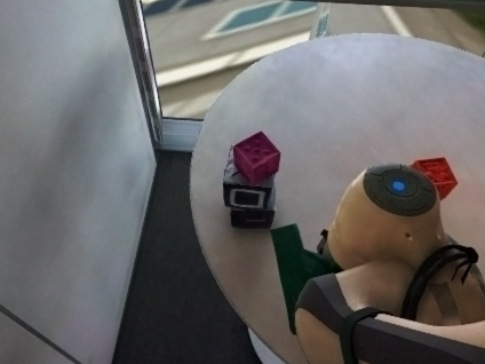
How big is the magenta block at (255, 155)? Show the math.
Real span ≈ 7.4 cm
Endpoints: (245, 139), (268, 177)
Span in pixels = √((268 - 245)² + (177 - 139)²) = 44 px
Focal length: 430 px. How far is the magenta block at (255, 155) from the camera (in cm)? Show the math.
Distance = focal length × real span / span in pixels = 430 × 7.4 / 44 = 72.3 cm
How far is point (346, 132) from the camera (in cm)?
95.9
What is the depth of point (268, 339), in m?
0.694
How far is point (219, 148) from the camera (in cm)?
93.3
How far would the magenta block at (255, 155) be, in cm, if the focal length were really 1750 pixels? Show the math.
Distance = focal length × real span / span in pixels = 1750 × 7.4 / 44 = 294.3 cm
